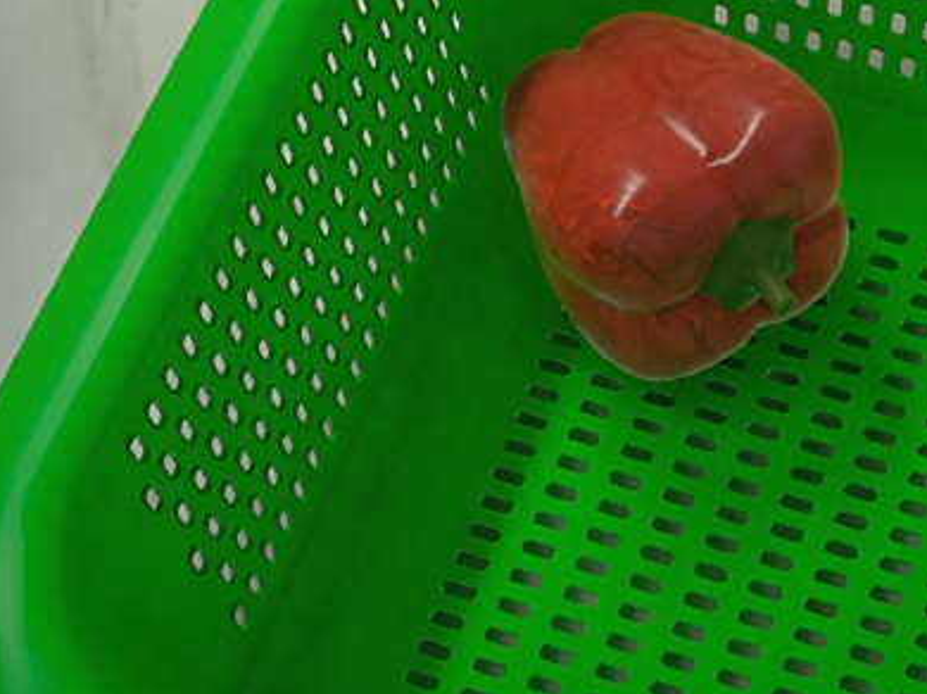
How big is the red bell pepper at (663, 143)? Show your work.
Physical size ≈ 7.1 cm
Edge pixels: (603, 23), (755, 327)
Apparent size = √((755 - 603)² + (327 - 23)²) = 340 px
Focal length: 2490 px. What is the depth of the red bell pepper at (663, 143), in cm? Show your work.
Distance = focal length × physical size / apparent size = 2490 × 7.1 / 340 = 52.0 cm
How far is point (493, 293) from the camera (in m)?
0.533
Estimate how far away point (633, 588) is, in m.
0.500
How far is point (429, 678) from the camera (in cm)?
49.6
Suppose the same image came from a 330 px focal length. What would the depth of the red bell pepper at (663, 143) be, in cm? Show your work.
Distance = focal length × physical size / apparent size = 330 × 7.1 / 340 = 6.9 cm
